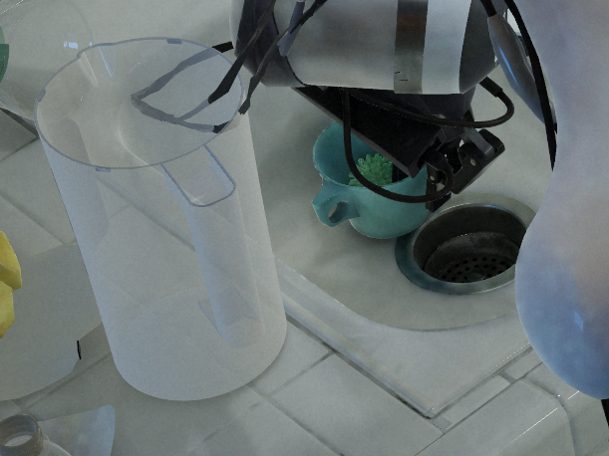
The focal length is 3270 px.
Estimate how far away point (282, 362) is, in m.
2.109
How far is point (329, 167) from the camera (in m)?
2.510
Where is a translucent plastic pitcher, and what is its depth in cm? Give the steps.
Pixel: (150, 111)
Edges: (127, 40), (192, 400)
Span in pixels = √((192 - 127)² + (400 - 40)²) = 366 px
Actual span ≈ 23.3 cm
Depth = focal length × actual span / span in pixels = 3270 × 23.3 / 366 = 208.2 cm
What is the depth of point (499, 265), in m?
2.535
